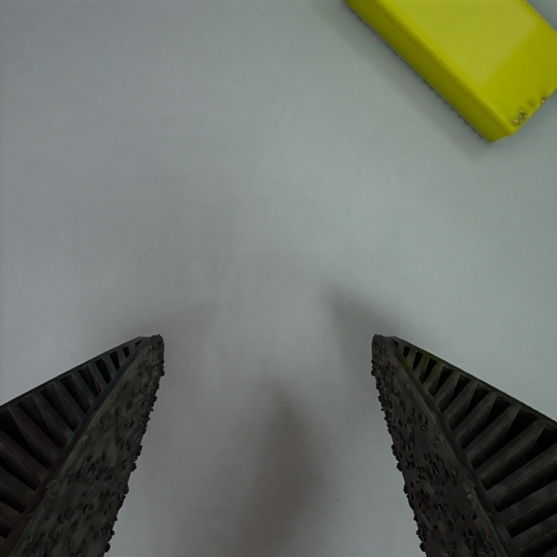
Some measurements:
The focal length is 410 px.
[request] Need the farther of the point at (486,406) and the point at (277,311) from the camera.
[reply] I'd go with the point at (277,311).
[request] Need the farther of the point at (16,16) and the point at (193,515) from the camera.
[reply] I'd go with the point at (193,515).
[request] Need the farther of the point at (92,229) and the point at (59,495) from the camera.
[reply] I'd go with the point at (92,229).
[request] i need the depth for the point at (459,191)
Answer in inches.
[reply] It's 5.7 in away.
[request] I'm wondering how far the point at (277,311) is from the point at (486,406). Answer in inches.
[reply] Somewhere around 3.5 in.
